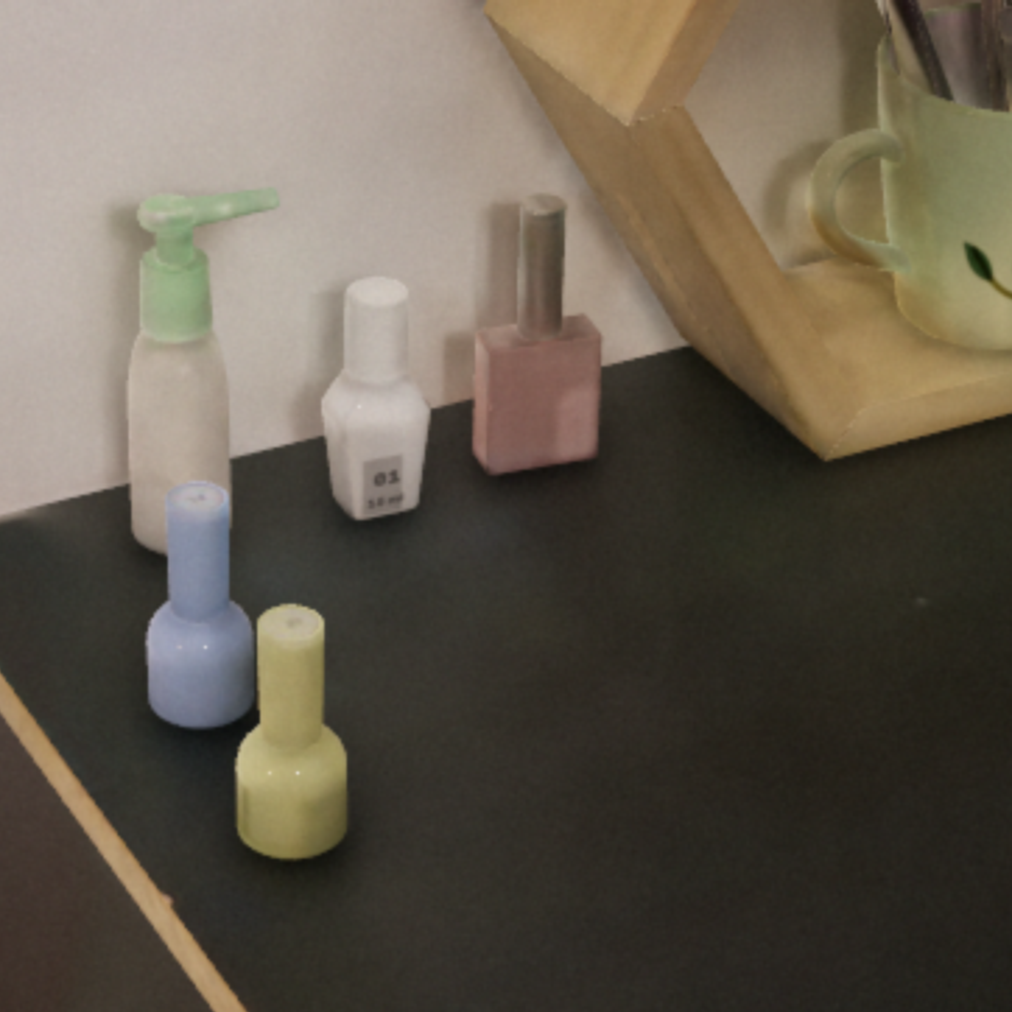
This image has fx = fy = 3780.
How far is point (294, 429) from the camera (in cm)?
122.3
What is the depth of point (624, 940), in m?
0.992
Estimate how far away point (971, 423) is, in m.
1.216
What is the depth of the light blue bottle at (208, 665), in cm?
107.0
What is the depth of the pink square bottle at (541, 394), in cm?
120.0
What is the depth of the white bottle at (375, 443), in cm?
116.9
